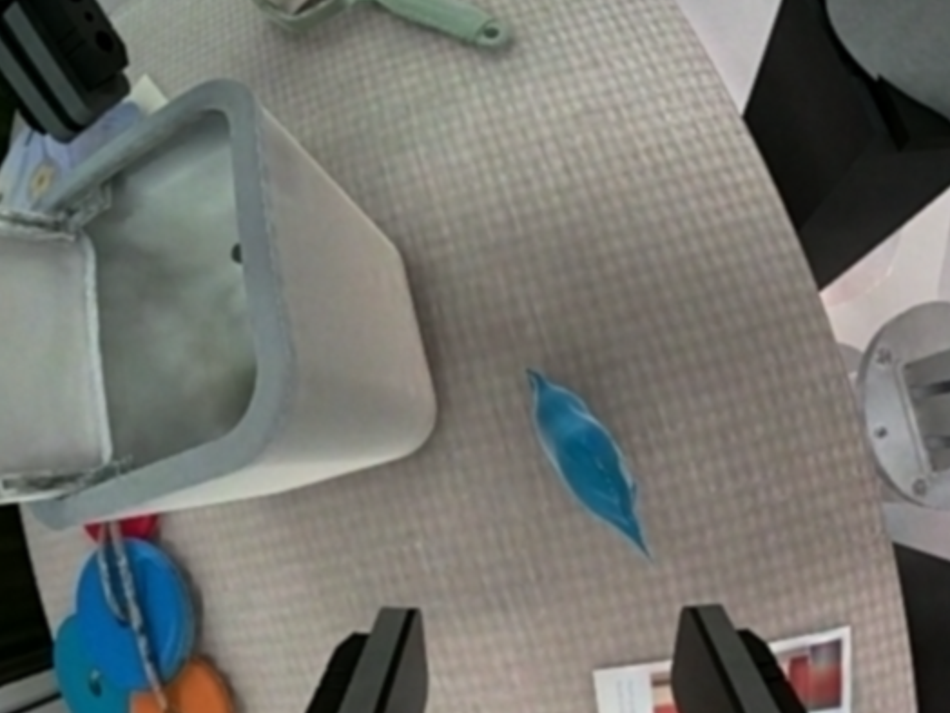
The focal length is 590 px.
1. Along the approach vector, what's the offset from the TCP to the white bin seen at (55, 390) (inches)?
Looks like 3.4 in.
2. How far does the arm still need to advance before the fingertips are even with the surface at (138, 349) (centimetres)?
17.0 cm along the approach axis.
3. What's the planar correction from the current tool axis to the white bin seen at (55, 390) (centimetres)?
The alignment correction needed for the white bin seen at (55, 390) in the end effector's frame is 18.5 cm to the left and 3.4 cm up.
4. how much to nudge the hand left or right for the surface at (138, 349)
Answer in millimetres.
For the surface at (138, 349): 203 mm to the left.
